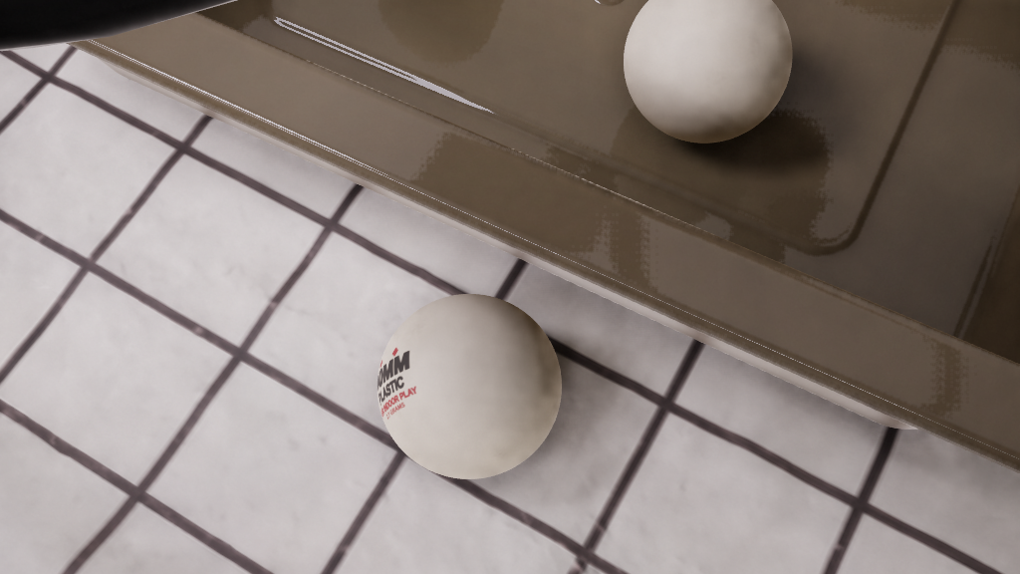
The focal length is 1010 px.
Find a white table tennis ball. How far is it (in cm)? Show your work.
Location: (723, 65)
Edge pixels: (624, 71), (790, 71)
Span in pixels = 790 - 624 = 166 px
True span ~ 3.8 cm
Depth = focal length * true span / span in pixels = 1010 * 3.8 / 166 = 23.1 cm
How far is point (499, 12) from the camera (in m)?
0.280
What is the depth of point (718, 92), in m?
0.230
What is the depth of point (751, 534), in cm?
22.4
